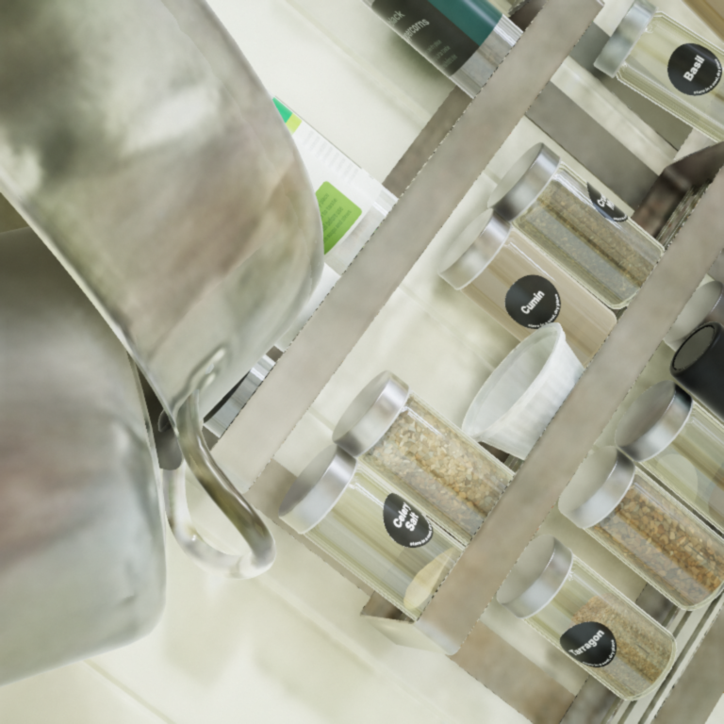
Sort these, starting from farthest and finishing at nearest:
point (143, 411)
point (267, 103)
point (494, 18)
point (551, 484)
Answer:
1. point (494, 18)
2. point (551, 484)
3. point (143, 411)
4. point (267, 103)

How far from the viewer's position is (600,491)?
79.7 centimetres

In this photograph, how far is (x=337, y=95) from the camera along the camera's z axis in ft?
2.727

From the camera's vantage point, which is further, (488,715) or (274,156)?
(488,715)

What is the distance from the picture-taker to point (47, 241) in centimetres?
41.1

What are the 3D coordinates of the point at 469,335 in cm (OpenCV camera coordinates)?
(5.8, -1.4, 84.1)

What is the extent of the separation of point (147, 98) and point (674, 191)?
0.519 metres

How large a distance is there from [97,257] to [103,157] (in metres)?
0.027

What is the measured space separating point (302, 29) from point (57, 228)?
437mm

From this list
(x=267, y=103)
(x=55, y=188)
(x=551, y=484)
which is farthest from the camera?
(x=551, y=484)

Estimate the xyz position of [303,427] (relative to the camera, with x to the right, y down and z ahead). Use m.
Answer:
(-0.030, 0.034, 0.806)

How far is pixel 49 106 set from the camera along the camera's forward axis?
413mm

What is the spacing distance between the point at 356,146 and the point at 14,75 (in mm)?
433

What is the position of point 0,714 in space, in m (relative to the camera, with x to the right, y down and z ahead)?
(-0.172, 0.168, 0.744)

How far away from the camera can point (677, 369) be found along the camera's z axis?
0.815 m

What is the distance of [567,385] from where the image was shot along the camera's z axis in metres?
0.766

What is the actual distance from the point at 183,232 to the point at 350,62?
0.414 m

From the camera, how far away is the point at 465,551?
73.5 cm

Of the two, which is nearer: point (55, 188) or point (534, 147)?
point (55, 188)

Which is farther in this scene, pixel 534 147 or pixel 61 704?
pixel 534 147

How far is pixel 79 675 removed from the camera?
75.7cm

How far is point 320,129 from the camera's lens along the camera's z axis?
0.826 meters

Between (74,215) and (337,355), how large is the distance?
0.316m
